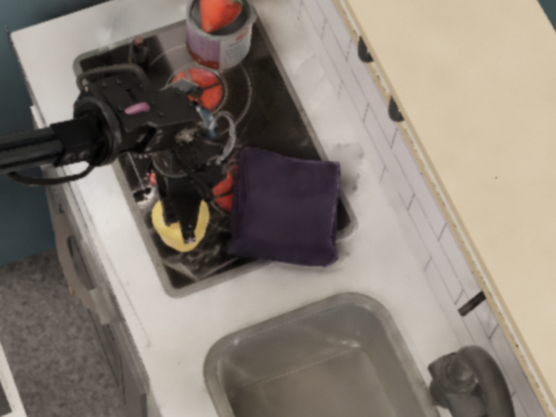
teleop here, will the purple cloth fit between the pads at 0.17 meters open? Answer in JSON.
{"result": true}

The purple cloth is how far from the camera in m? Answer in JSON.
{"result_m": 1.27}

